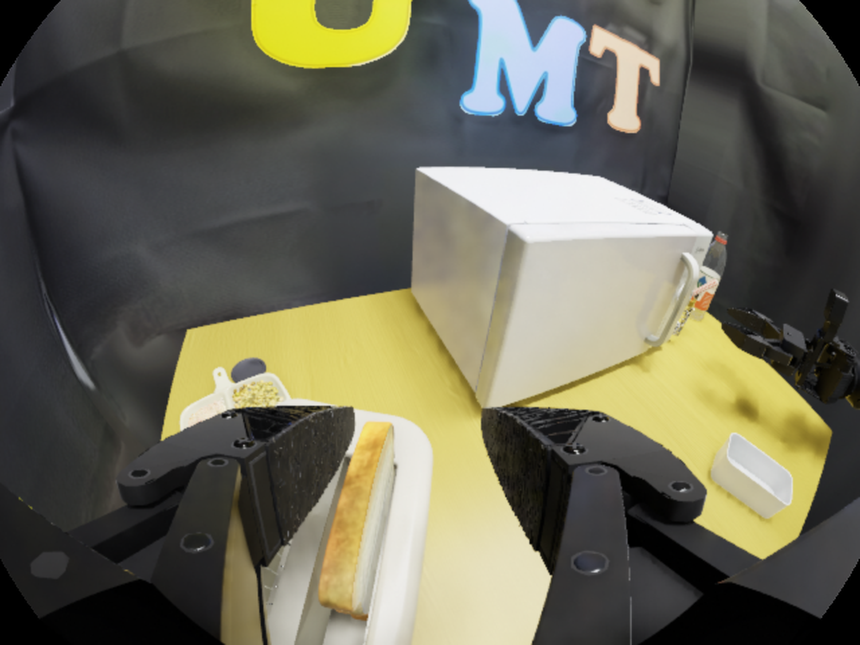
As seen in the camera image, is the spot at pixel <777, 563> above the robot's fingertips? No.
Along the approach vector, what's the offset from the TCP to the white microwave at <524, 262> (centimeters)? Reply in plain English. The forward distance from the fingertips along the gripper's axis to the white microwave at <524, 262> is 15.8 cm.
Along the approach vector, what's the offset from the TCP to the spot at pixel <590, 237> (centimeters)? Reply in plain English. The forward distance from the fingertips along the gripper's axis to the spot at pixel <590, 237> is 17.1 cm.
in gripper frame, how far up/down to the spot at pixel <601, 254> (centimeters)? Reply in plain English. The gripper's vertical error to the spot at pixel <601, 254>, expressed in its own frame, is 11.4 cm up.
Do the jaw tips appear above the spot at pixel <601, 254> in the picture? No.
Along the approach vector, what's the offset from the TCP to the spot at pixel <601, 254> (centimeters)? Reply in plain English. The forward distance from the fingertips along the gripper's axis to the spot at pixel <601, 254> is 19.1 cm.
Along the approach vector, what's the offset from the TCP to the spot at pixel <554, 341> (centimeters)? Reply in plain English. The forward distance from the fingertips along the gripper's axis to the spot at pixel <554, 341> is 24.9 cm.
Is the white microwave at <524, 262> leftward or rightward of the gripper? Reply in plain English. To line up with the white microwave at <524, 262>, the gripper must shift right.
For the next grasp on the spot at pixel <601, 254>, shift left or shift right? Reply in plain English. From the hand's current position, the spot at pixel <601, 254> is to the right.
